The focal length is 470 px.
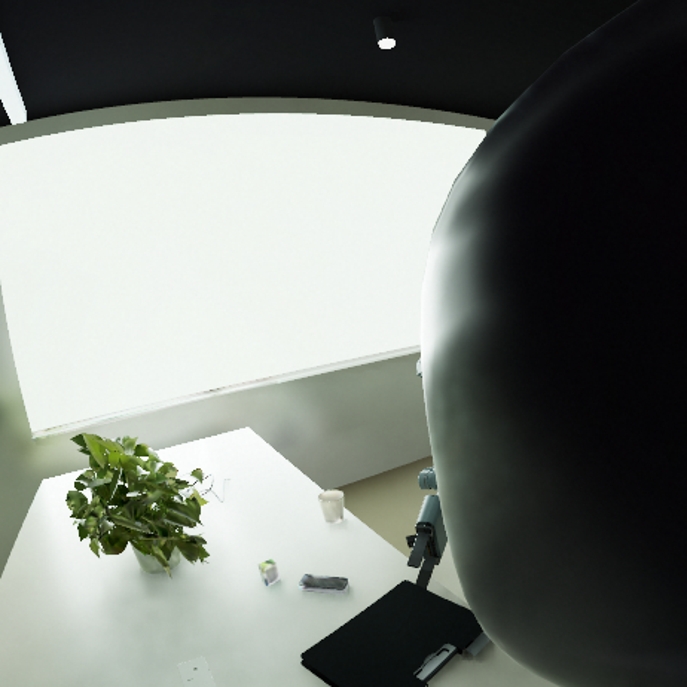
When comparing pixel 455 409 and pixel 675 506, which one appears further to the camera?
pixel 455 409

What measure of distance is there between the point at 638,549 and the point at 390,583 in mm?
1035

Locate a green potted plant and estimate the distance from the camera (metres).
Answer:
(133,518), 1.022 metres

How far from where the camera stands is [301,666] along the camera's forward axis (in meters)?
0.773

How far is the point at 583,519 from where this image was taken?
149 millimetres

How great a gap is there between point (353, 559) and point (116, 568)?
0.714 m

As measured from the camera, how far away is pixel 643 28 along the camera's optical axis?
0.085 meters

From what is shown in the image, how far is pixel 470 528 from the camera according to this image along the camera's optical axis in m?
0.260

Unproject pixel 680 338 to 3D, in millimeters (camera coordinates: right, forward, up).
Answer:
(82, 95, 4)

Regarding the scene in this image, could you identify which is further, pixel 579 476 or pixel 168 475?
pixel 168 475

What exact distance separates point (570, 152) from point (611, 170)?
0.049 feet

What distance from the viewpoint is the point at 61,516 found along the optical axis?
154.1 cm

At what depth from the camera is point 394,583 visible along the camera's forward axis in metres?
1.024

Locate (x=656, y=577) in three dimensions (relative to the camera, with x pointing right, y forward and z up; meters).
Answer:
(0.108, 0.121, -0.076)

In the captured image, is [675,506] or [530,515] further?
[530,515]

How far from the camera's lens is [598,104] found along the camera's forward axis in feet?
0.329

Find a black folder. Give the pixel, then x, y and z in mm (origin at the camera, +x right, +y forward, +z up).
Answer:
(396, 641), at (109, 792, -584)

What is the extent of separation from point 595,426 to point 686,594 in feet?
0.224

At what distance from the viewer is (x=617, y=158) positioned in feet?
0.322
